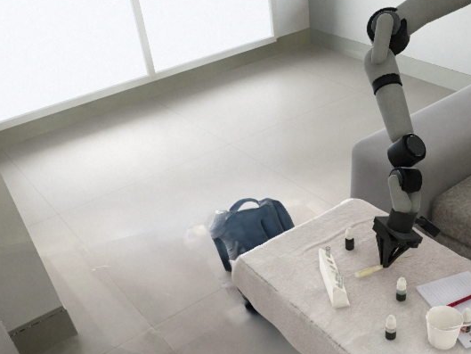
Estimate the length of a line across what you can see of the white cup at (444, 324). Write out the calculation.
Real size: about 8.4 cm
Endpoints: (444, 305), (444, 349)
Size in the image = 349 - 305 = 44 px
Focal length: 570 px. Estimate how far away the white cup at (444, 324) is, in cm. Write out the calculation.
Depth = focal length * real size / size in the image = 570 * 8.4 / 44 = 108.8 cm
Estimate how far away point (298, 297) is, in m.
1.250
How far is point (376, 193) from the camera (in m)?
2.256
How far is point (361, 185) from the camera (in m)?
2.301
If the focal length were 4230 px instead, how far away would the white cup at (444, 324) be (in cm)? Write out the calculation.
Depth = focal length * real size / size in the image = 4230 * 8.4 / 44 = 807.5 cm
